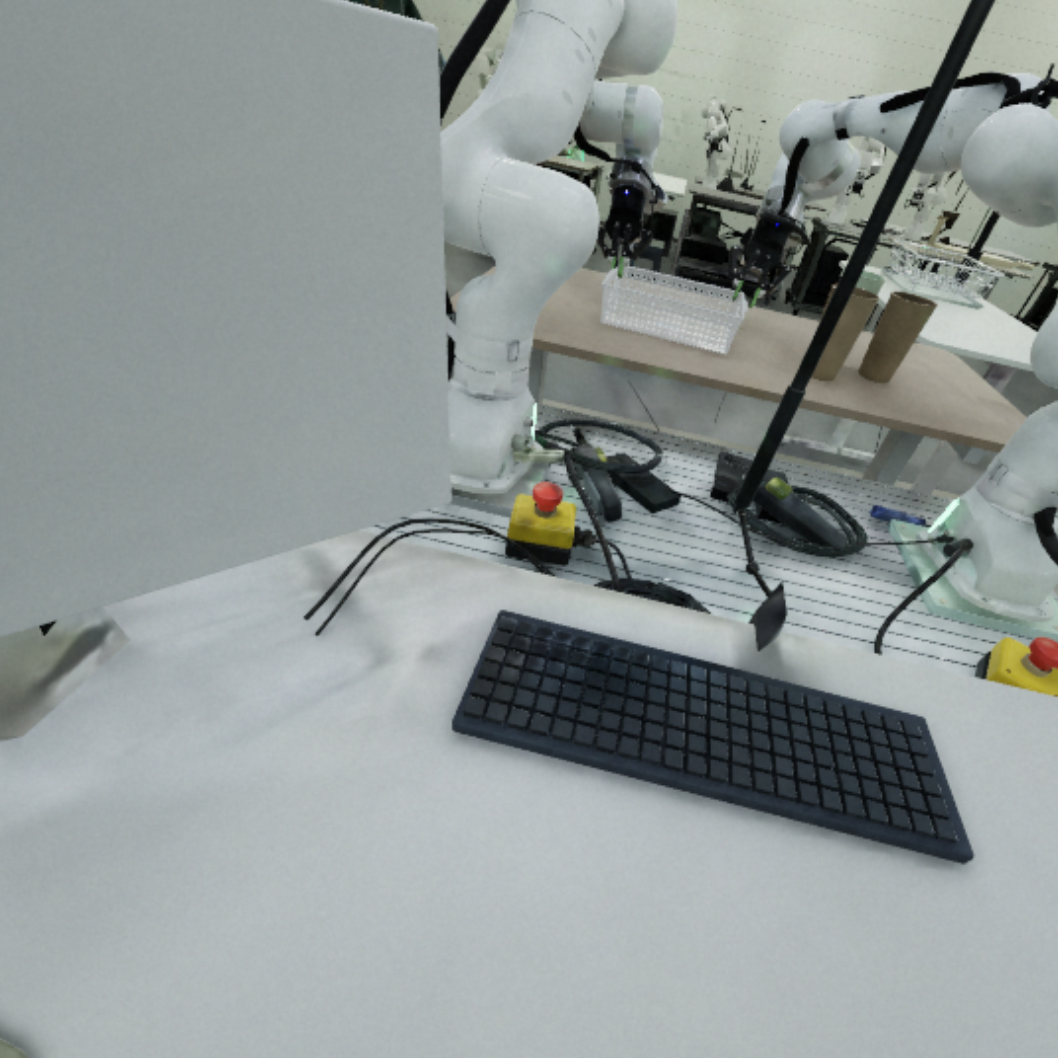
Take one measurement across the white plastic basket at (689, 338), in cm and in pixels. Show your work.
Physical size ≈ 27.7 cm
Opposite edges: (604, 290), (742, 325)
Apparent size = √((742 − 604)² + (325 − 290)²) = 142 px
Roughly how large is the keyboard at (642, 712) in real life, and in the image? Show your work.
Physical size ≈ 43.1 cm
Opposite edges: (473, 668), (951, 792)
Apparent size = √((951 − 473)² + (792 − 668)²) = 494 px
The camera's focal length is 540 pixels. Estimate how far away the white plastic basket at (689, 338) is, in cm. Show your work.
Distance from the camera = focal length × physical size ÷ apparent size = 540 × 27.7 ÷ 142 = 105.3 cm
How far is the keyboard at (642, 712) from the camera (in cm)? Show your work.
Distance from the camera = focal length × physical size ÷ apparent size = 540 × 43.1 ÷ 494 = 47.1 cm
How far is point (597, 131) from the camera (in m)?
1.085
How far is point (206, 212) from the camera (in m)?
0.274
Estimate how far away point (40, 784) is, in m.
0.374
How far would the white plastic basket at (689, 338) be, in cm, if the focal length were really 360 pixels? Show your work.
Distance from the camera = focal length × physical size ÷ apparent size = 360 × 27.7 ÷ 142 = 70.2 cm
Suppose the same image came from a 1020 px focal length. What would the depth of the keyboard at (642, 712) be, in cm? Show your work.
Distance from the camera = focal length × physical size ÷ apparent size = 1020 × 43.1 ÷ 494 = 89.0 cm
